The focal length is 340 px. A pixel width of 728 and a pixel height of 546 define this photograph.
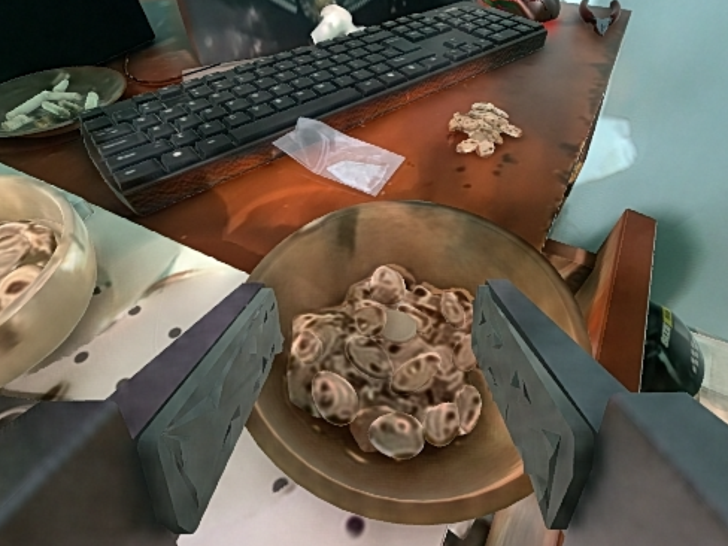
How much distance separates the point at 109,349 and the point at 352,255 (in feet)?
0.35

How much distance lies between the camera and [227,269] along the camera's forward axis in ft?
0.57

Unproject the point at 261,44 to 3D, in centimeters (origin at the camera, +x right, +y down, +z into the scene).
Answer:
(-10.2, -23.5, 38.4)

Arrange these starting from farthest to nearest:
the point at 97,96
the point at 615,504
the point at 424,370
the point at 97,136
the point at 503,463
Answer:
the point at 97,96 → the point at 97,136 → the point at 424,370 → the point at 503,463 → the point at 615,504

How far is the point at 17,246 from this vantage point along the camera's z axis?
14.8cm

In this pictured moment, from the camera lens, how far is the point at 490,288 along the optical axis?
6.5cm

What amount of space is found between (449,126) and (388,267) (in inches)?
7.40

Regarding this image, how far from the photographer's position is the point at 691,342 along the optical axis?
0.55m

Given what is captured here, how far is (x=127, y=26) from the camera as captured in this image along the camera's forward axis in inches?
16.58

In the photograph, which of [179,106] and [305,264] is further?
[179,106]

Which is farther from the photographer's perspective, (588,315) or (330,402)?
(588,315)

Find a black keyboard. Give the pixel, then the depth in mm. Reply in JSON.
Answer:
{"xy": [391, 67], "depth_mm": 317}

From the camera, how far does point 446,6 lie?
422mm

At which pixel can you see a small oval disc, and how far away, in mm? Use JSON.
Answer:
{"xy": [467, 399], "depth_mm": 103}

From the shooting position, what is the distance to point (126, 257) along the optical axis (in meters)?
0.18

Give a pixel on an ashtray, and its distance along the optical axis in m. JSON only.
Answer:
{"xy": [100, 82], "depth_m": 0.352}

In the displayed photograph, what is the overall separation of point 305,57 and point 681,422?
37.9 cm

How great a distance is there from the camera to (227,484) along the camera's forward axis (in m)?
0.11

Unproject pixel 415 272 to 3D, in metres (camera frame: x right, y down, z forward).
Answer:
(0.023, 0.001, 0.142)
